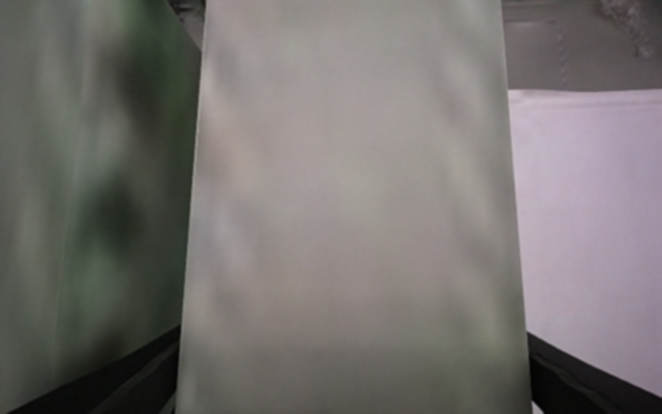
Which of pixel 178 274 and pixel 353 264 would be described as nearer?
pixel 353 264

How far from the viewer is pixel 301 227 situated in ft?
0.207

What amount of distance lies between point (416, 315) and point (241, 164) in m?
0.052

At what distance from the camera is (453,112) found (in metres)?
0.066

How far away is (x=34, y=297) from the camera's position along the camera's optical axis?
0.061 metres

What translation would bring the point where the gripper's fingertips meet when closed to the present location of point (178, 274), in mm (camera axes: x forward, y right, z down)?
(9, -63, -12)

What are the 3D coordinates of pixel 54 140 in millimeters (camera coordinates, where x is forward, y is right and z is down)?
(65, -65, -16)

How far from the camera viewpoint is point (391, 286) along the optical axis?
61 mm

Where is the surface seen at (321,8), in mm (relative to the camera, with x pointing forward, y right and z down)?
(70, -2, -50)

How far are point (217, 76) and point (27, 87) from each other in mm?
46

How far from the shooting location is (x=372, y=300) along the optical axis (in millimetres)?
61

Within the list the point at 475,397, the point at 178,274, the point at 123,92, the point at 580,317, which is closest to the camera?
the point at 475,397

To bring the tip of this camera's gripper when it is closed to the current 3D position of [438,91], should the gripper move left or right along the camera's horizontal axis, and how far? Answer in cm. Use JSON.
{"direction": "right", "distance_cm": 2.0}

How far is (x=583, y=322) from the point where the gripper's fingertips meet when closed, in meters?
0.205

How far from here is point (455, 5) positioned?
7.0 cm

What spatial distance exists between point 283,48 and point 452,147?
0.157 ft

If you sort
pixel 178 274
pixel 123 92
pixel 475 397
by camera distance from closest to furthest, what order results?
pixel 475 397 → pixel 123 92 → pixel 178 274

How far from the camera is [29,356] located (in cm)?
5.9

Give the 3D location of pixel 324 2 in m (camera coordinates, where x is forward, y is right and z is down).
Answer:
(0.071, -0.002, -0.052)

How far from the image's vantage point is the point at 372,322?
60 millimetres

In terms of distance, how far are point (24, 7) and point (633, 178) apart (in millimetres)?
337

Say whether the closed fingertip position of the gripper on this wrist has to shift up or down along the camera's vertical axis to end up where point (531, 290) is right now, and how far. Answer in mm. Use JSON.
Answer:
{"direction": "down", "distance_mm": 22}

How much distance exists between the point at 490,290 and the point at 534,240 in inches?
7.25

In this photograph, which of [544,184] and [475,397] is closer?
[475,397]

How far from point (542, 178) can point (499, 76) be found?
187mm

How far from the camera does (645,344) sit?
193mm

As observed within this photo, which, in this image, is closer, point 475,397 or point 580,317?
point 475,397
